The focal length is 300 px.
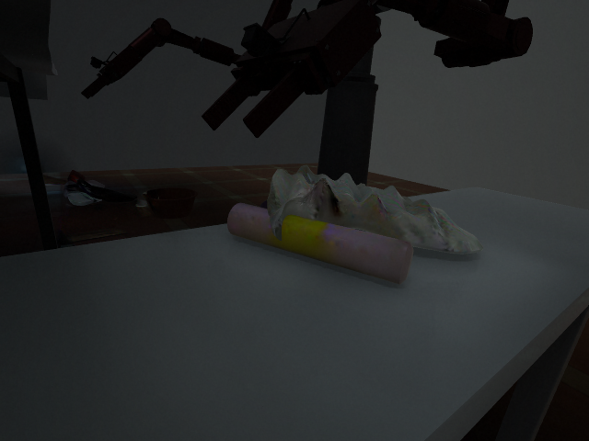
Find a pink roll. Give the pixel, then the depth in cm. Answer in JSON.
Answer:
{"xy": [319, 241], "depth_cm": 22.6}

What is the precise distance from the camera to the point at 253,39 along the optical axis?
1.005ft

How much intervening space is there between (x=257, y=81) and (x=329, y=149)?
0.587m

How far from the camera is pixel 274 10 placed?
112.6cm

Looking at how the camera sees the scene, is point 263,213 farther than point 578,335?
No

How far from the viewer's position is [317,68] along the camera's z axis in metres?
0.297

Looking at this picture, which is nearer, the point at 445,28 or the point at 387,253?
the point at 387,253

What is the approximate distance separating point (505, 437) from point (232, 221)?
655mm

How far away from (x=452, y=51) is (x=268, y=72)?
20.73 inches

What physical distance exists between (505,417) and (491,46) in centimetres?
68.9

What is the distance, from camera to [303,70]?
0.291 meters

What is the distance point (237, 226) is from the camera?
26.2 cm

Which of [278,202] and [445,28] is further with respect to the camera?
[445,28]

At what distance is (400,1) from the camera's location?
1.461 feet

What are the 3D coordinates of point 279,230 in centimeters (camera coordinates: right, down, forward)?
(-1.2, 0.8, 24.1)

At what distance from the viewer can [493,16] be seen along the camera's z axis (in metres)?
0.526

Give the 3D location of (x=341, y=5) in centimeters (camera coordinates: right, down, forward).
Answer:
(4.8, -21.7, 30.6)

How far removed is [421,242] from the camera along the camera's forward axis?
0.256 meters
